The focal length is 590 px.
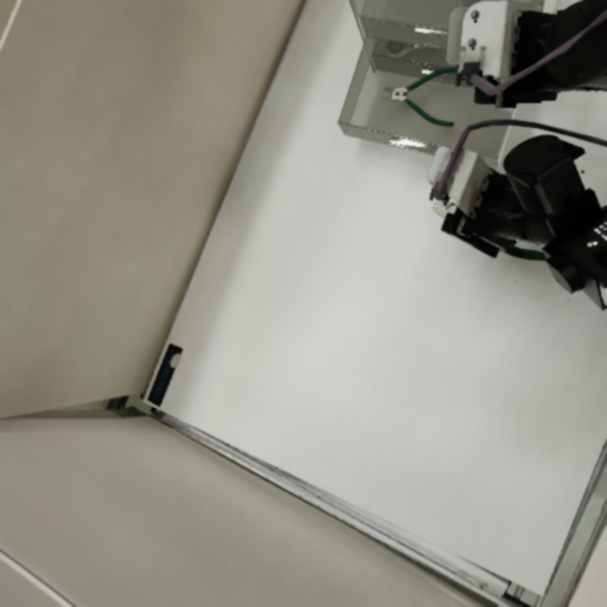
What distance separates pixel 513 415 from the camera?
34.76 inches

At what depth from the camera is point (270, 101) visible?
3.417 ft

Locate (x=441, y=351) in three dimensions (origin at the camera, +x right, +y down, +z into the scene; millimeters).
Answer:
(216, 75, 921)

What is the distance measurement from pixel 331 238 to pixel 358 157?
0.14m

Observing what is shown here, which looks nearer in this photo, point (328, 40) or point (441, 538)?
point (441, 538)

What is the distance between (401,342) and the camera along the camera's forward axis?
0.94 meters

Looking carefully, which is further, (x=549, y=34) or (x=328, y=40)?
(x=328, y=40)

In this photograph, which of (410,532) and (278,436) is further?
(278,436)

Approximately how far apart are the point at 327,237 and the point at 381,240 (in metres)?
0.09

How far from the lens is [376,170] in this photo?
977 millimetres

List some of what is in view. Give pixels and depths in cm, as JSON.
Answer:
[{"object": "green handled pliers", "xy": [395, 91], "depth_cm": 90.9}]

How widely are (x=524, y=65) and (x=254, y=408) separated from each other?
67.4cm

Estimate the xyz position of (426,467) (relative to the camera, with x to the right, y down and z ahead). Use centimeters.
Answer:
(19.0, 25.4, 91.0)

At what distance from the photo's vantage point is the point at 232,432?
1.00 meters

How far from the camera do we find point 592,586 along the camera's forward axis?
824 millimetres

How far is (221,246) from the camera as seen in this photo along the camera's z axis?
1.04 meters

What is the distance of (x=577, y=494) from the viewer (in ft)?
2.79

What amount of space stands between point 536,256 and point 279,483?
1.819 feet
